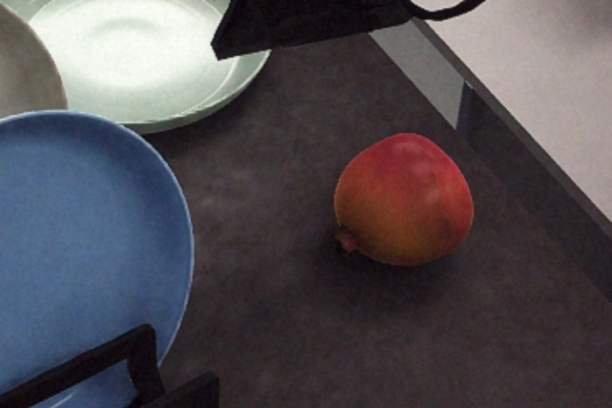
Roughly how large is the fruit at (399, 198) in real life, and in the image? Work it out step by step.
True size ≈ 7.8 cm
Edge pixels: (334, 194), (471, 204)
Apparent size = √((471 − 334)² + (204 − 194)²) = 137 px
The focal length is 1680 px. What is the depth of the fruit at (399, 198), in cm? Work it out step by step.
Distance = focal length × true size / apparent size = 1680 × 7.8 / 137 = 95.6 cm
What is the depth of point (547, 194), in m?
1.369
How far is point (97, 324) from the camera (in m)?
0.915
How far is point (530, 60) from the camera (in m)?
1.120
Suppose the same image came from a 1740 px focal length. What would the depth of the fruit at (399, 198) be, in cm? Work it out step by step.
Distance = focal length × true size / apparent size = 1740 × 7.8 / 137 = 99.1 cm
